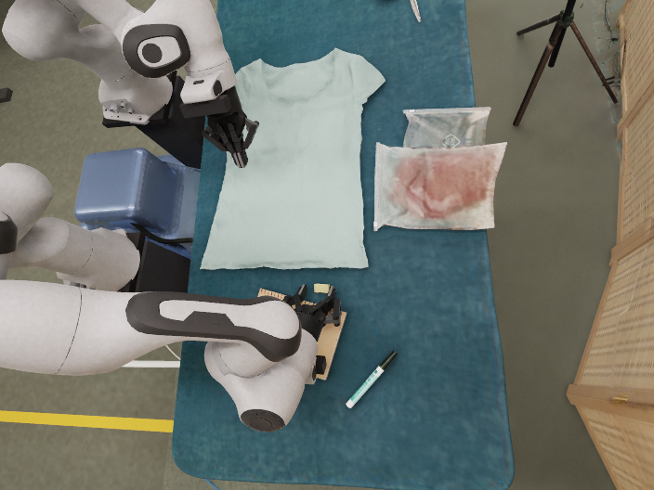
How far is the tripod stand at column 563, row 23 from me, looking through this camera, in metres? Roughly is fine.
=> 1.37 m
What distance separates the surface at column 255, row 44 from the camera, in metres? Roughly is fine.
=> 1.23 m
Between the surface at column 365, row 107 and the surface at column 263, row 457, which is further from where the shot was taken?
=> The surface at column 365, row 107
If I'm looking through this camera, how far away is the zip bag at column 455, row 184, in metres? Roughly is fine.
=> 0.91 m
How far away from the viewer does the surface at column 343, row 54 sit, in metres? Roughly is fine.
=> 1.12 m
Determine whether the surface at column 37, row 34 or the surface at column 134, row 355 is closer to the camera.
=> The surface at column 134, row 355
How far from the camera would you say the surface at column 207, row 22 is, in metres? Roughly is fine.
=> 0.77 m
